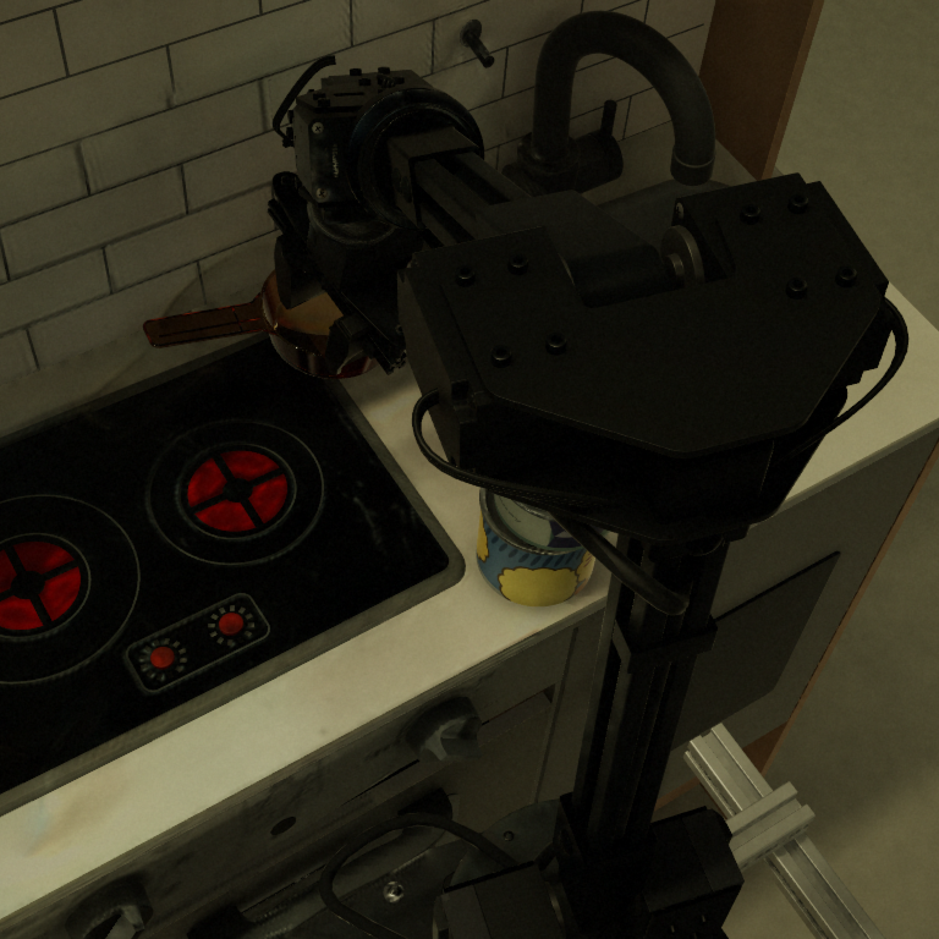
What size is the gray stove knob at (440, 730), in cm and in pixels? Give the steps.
Actual span ≈ 4.0 cm
Edge pixels: (407, 733), (480, 727)
Span in pixels = √((480 - 407)² + (733 - 727)²) = 73 px
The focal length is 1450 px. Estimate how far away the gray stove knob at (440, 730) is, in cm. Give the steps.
Distance = focal length · actual span / span in pixels = 1450 · 4.0 / 73 = 79.5 cm
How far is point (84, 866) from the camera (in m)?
0.647
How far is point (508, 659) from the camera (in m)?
0.755
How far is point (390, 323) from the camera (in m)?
0.646
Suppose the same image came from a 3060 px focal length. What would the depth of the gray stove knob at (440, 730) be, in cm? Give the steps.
Distance = focal length · actual span / span in pixels = 3060 · 4.0 / 73 = 167.7 cm
